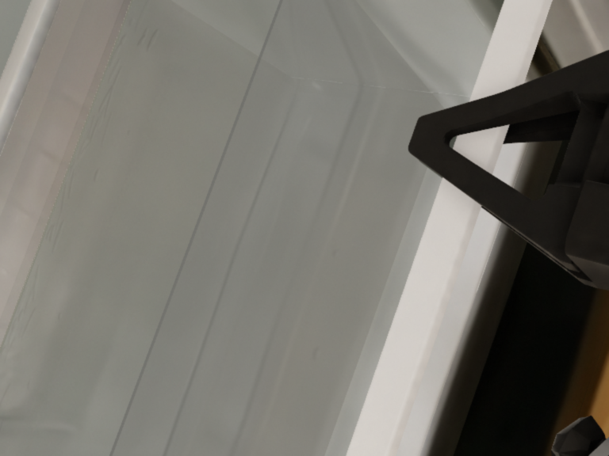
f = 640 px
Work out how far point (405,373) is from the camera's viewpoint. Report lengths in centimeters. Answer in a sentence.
Point (405,373) is at a depth of 22.2 cm.
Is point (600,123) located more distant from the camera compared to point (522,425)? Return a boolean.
False
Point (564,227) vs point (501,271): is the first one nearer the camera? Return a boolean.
True
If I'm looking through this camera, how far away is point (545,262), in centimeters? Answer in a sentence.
Measured from the camera, point (545,262) is 57.4 cm away.
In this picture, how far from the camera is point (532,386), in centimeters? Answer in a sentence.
Point (532,386) has a depth from the camera of 56.6 cm.
